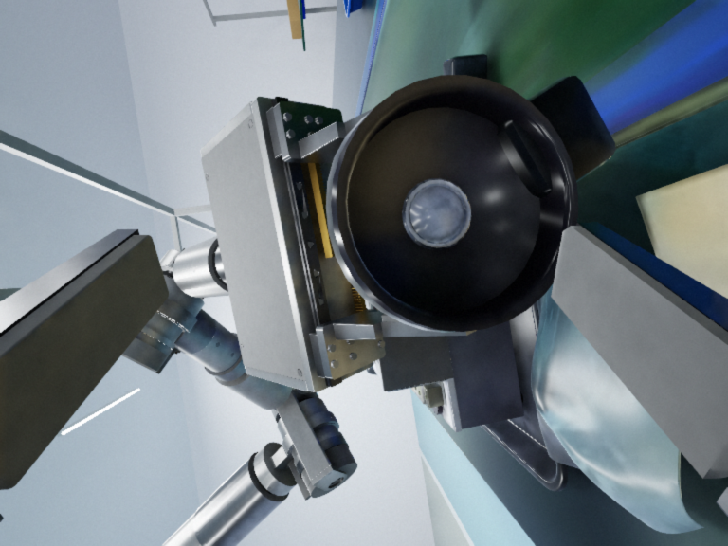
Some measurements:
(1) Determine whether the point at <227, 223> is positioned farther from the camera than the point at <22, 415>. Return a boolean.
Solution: true
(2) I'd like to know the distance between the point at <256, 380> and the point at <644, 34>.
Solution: 45.8 cm
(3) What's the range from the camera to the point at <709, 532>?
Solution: 21.7 cm
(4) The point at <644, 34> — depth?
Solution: 21.2 cm
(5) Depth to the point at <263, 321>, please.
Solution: 22.1 cm
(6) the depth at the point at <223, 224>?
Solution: 23.8 cm
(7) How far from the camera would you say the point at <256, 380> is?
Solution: 45.3 cm
